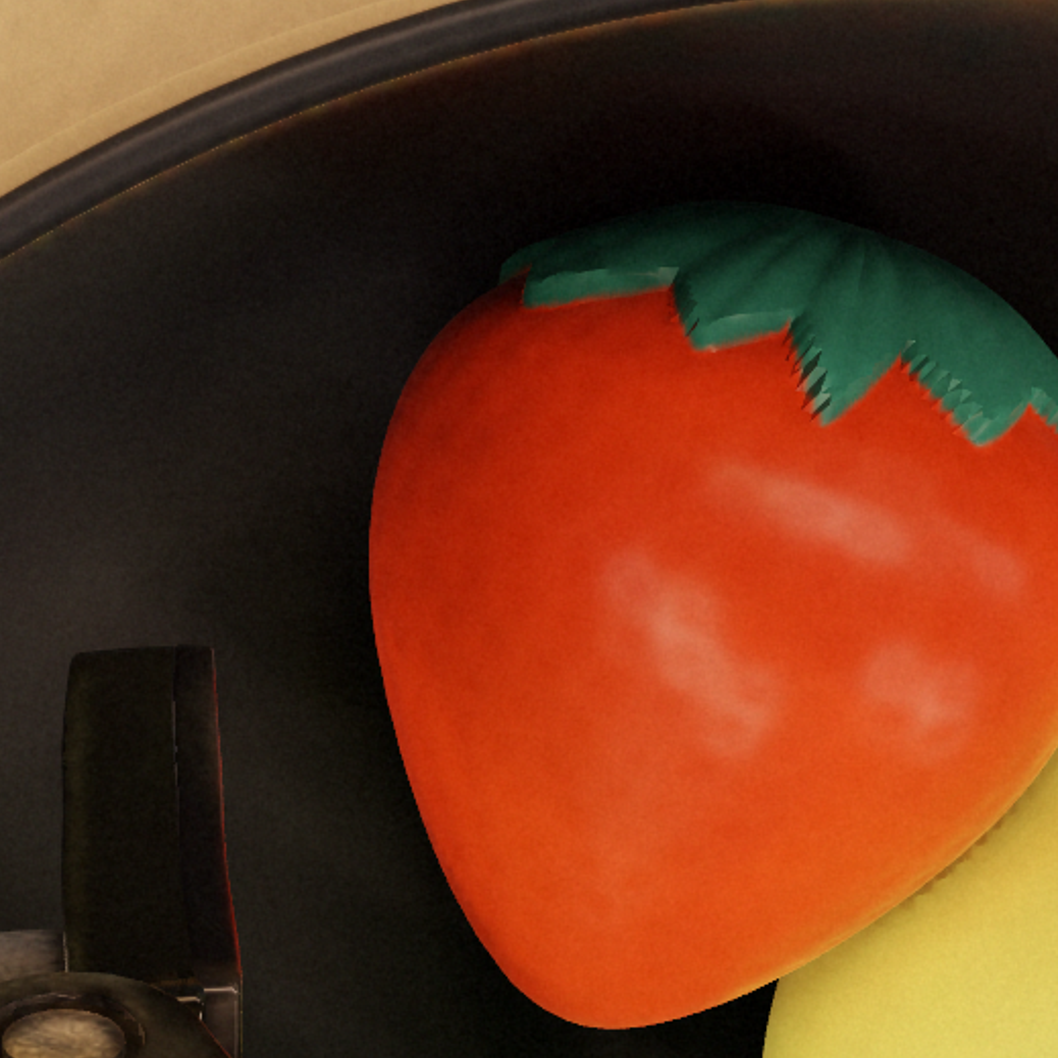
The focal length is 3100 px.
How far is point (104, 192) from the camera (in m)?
0.135
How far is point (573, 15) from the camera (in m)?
0.134
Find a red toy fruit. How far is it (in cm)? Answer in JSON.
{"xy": [798, 610], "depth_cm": 16.9}
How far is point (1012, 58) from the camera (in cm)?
17.0
